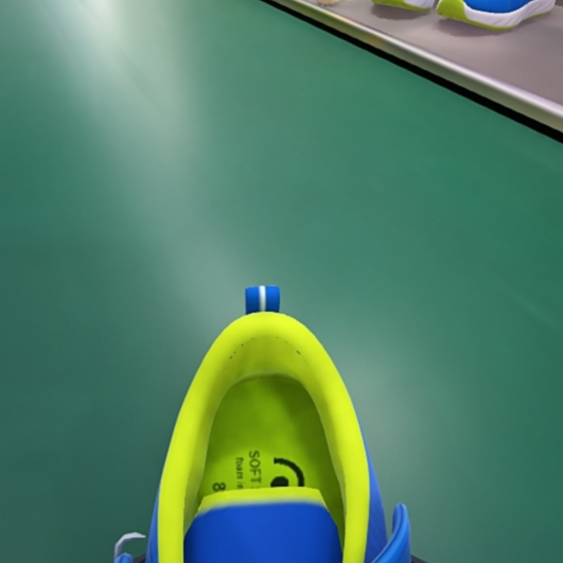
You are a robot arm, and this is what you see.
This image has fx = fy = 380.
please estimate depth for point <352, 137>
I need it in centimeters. Maybe 34.8 centimeters.
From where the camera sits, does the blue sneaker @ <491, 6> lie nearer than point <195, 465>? no
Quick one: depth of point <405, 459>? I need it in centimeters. Roughly 16.3 centimeters.
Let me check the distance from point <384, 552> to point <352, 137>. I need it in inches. About 13.2 inches, straight-line.
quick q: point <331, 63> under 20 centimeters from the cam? no
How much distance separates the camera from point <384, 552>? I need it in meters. It's 0.068 meters away.
